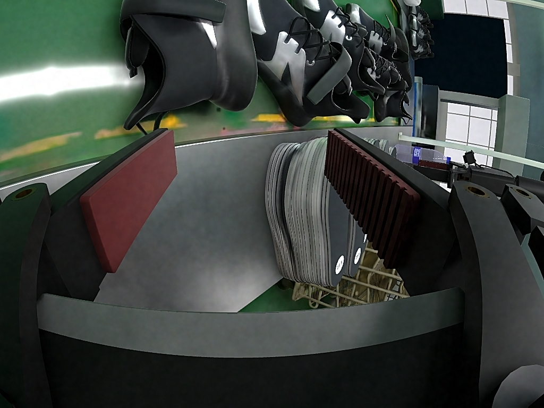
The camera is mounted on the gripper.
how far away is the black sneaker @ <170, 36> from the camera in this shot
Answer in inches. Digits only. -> 6.2
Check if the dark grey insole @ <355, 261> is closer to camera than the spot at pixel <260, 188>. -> No.
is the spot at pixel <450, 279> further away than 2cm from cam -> Yes.
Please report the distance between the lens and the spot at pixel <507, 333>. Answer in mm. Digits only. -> 14
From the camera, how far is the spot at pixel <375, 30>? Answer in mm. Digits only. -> 479
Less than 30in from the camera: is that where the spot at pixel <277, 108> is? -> Yes.
